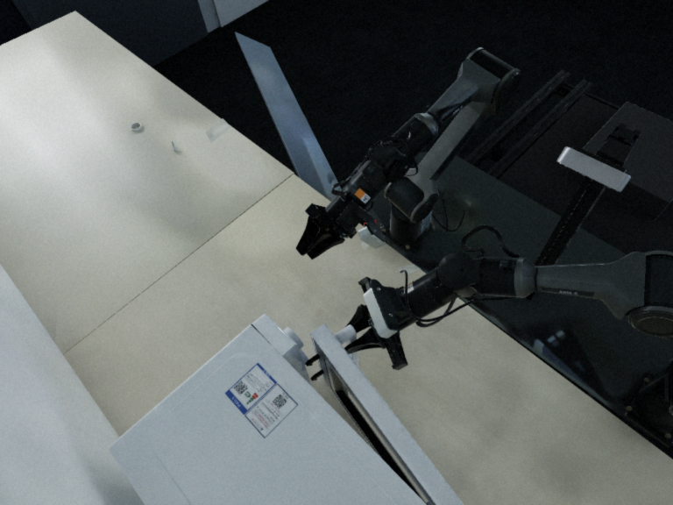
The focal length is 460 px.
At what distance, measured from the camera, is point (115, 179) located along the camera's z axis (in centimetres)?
129.2

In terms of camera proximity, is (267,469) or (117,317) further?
(117,317)

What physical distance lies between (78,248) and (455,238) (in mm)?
938

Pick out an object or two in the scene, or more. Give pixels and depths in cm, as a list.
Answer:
- white microwave (253, 408): 67.3 cm

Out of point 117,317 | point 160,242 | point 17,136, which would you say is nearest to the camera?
point 117,317

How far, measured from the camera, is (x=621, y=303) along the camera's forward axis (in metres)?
0.571

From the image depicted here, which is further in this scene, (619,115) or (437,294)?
(619,115)

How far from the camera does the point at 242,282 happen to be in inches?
42.74

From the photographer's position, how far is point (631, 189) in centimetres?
109.8

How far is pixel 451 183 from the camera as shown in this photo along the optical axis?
1172 mm

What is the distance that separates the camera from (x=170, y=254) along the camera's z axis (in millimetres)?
1143

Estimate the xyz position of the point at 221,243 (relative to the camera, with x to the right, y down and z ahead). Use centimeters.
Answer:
(-28.7, -2.3, 115.0)

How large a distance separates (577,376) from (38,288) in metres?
1.224

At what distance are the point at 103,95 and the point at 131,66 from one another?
0.507ft

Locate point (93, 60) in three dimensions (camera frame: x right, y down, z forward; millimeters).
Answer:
(-845, -668, 1603)

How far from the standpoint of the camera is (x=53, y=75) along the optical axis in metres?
1.569

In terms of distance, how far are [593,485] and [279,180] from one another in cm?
96.4

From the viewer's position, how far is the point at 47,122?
1441mm
